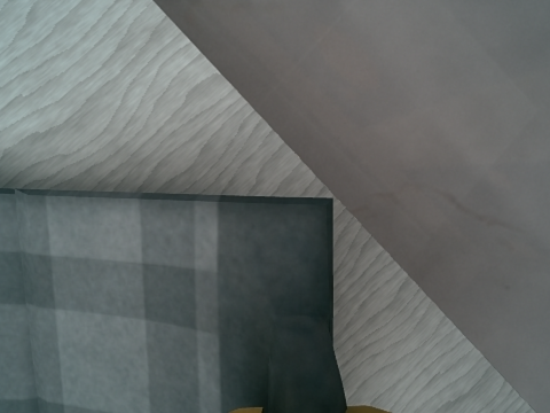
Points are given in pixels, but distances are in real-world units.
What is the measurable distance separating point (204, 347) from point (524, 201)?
0.795 feet

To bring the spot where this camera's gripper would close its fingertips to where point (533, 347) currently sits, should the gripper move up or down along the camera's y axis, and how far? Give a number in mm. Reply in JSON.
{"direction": "down", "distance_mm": 45}

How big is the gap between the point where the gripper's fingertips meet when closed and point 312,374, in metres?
0.015

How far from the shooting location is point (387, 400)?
16.7cm

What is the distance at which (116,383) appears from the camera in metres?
0.120

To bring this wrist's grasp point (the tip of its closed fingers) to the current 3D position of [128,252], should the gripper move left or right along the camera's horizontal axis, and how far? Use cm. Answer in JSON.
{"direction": "left", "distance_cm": 3.9}

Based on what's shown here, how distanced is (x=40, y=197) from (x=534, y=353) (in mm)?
289

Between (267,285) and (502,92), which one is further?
(502,92)

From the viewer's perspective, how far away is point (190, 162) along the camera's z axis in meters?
0.152

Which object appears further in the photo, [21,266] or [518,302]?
[518,302]

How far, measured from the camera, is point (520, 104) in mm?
278

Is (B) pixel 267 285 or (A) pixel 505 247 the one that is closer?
(B) pixel 267 285

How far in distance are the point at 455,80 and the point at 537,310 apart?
0.147 metres

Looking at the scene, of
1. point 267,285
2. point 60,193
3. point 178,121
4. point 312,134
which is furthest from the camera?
point 312,134

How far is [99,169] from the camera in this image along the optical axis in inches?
5.83

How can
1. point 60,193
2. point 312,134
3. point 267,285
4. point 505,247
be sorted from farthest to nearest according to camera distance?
point 505,247
point 312,134
point 60,193
point 267,285

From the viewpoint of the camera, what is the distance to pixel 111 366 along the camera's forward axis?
0.393ft

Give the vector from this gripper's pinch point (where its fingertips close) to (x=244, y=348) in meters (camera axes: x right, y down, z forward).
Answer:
(-0.011, -0.012, 0.009)

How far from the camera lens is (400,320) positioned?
0.545 ft

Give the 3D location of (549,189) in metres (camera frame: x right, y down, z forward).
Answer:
(0.165, -0.010, 0.284)

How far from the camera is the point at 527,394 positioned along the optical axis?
11.36 inches

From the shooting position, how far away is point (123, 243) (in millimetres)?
113

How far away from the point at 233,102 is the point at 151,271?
2.58 inches

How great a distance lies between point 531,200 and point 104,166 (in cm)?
24.5

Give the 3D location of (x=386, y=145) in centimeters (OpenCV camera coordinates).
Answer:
(6.2, -3.4, 26.6)

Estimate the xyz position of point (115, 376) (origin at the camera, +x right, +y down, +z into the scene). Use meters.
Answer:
(-0.040, 0.042, 0.120)
